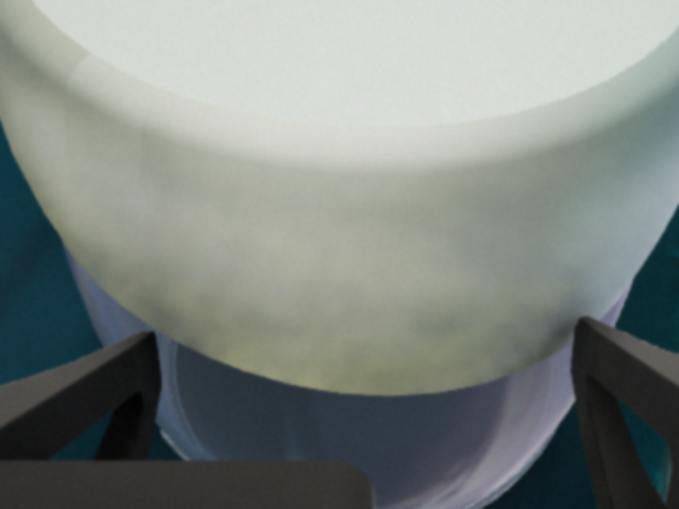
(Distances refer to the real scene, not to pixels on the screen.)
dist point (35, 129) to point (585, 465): 8.5 inches.
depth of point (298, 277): 6.2 inches.
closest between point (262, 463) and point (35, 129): Point (262, 463).
